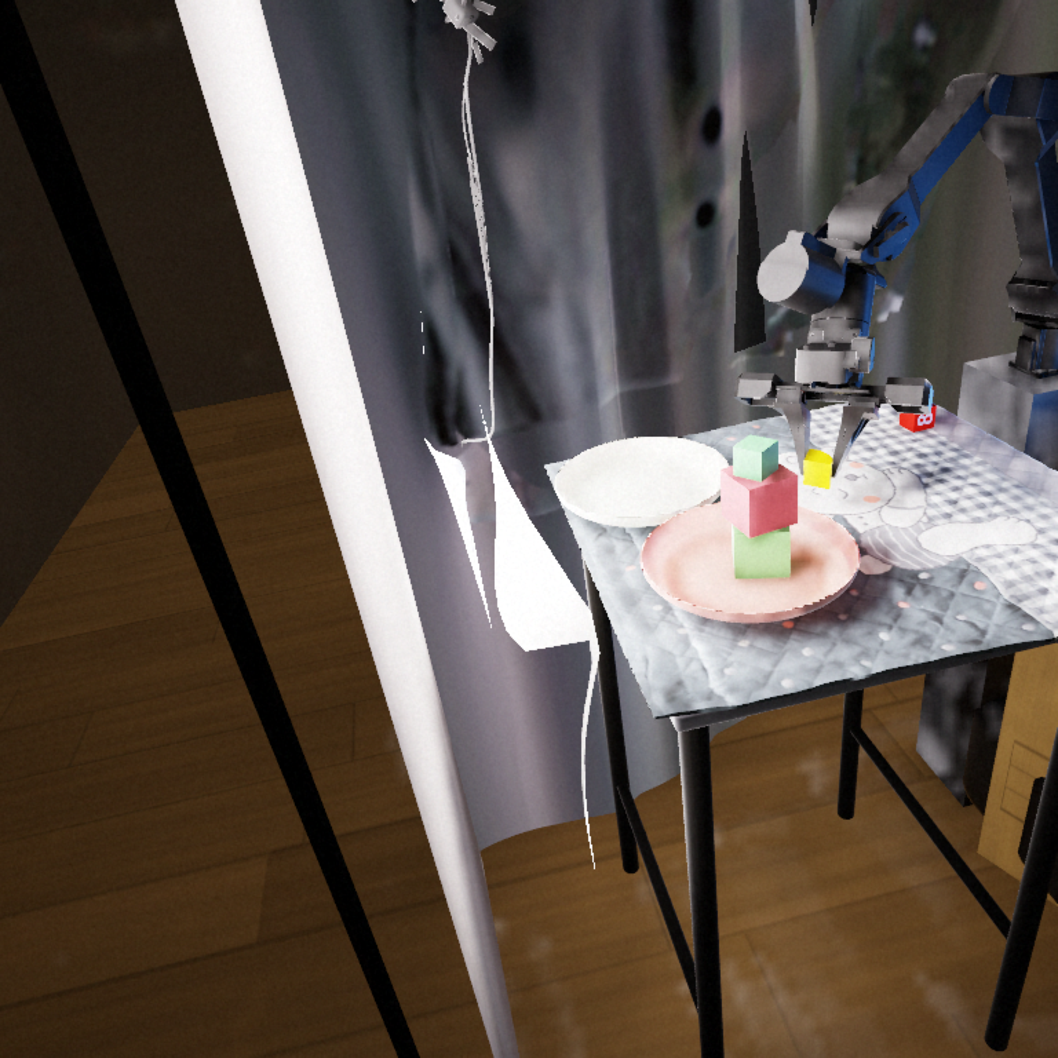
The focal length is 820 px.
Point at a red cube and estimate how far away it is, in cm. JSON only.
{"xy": [759, 504], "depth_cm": 71.9}
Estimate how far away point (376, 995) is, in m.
0.590
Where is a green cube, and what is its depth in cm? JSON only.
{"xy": [769, 551], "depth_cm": 74.6}
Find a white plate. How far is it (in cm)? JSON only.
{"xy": [624, 489], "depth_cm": 95.3}
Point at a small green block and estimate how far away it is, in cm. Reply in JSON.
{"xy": [755, 460], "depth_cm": 71.1}
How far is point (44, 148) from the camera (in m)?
0.314
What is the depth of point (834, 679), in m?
0.644
